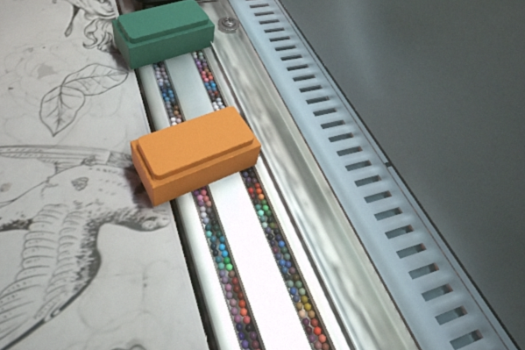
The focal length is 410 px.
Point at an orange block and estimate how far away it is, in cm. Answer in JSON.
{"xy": [209, 146], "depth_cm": 21.8}
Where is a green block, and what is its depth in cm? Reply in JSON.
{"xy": [142, 27], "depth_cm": 27.5}
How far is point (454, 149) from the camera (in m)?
0.260
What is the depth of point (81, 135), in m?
0.244
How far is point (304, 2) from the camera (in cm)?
34.9
